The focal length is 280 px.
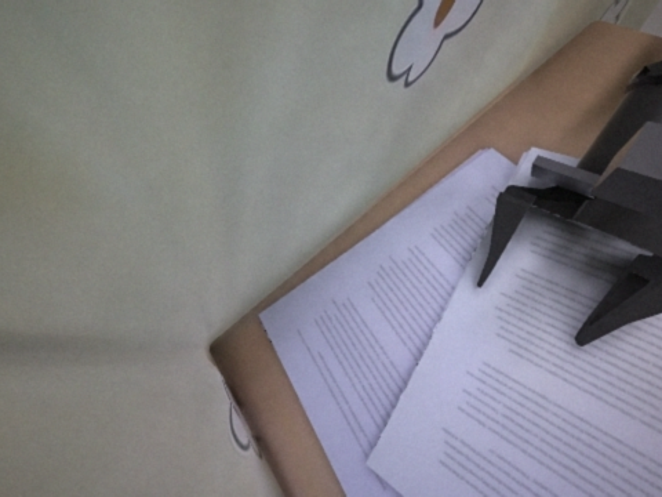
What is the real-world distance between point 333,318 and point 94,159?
208 millimetres

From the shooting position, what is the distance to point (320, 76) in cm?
14.6

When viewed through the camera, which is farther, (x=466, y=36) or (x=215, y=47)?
(x=466, y=36)

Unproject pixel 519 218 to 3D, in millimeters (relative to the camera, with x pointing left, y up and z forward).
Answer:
(-127, 20, 186)

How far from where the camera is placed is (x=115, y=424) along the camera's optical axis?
0.111 m

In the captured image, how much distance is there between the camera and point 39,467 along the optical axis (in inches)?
3.35

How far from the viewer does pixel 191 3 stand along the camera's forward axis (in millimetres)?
95

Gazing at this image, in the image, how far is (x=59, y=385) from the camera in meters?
0.102

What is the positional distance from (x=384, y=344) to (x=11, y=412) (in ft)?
0.713

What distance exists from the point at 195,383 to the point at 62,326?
8.0 centimetres

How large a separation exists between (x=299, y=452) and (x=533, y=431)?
17.9 centimetres

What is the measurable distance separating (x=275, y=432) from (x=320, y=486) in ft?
0.182

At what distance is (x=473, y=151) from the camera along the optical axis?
0.300 m

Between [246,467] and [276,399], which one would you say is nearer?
[246,467]

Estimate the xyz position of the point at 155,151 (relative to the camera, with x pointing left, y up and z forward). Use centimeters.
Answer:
(7.7, 4.2, 12.2)

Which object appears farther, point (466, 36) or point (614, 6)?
point (614, 6)

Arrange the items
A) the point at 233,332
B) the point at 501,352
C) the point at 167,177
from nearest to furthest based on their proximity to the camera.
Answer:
1. the point at 167,177
2. the point at 501,352
3. the point at 233,332

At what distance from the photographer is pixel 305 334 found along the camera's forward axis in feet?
0.871

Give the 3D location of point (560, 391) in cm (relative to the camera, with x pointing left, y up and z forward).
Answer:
(-16.4, -10.2, 19.6)

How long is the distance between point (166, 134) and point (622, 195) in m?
0.198

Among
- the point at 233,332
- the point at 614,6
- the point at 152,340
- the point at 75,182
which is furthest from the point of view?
the point at 614,6

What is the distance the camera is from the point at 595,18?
0.340 m

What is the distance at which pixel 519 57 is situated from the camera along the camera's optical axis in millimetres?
280
